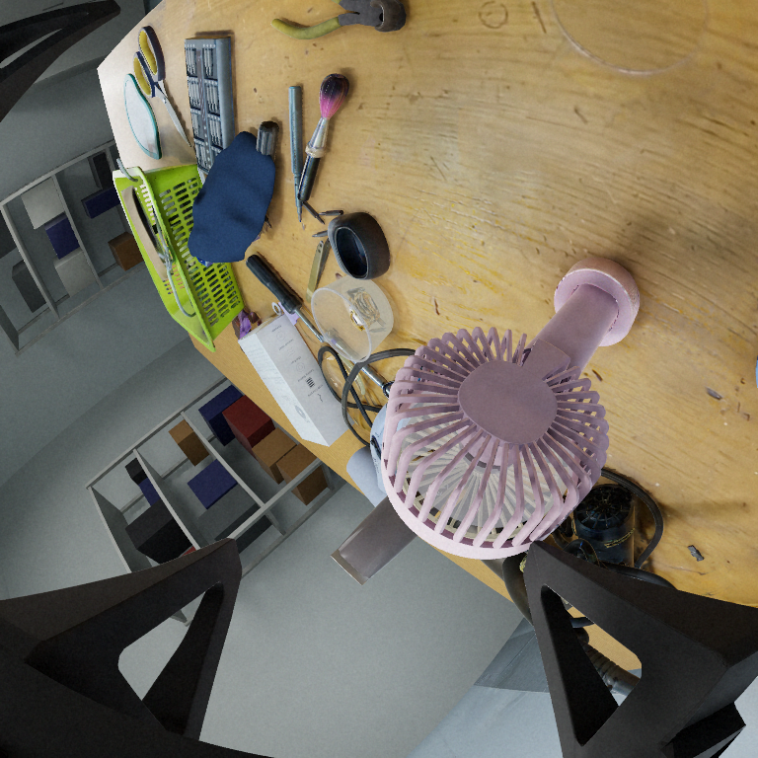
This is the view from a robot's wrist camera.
Before grasping the green plastic basket near (159,180), what lateral and vertical alignment move is needed, in m? Answer: 0.250 m left, 0.213 m up.
Please say if the dark blue cloth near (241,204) is on the left or right of the tool. Answer: Left.
How far ahead, along the approach direction, is the dark blue cloth from the gripper fingers, in m? Answer: 0.234 m.
How far do the fingertips need to slide left or right to match up with the clear plastic cup near (325,310), in m? Answer: 0.053 m left.
